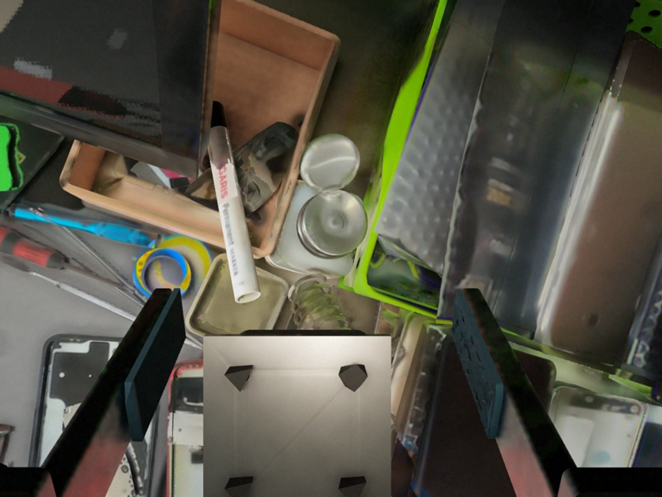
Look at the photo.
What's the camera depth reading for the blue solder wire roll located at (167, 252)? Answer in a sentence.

That's 366 millimetres.

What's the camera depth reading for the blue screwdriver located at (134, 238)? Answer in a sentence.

That's 369 millimetres.

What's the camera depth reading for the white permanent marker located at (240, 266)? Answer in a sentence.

That's 314 millimetres.

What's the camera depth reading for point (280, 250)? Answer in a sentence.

That's 352 millimetres.

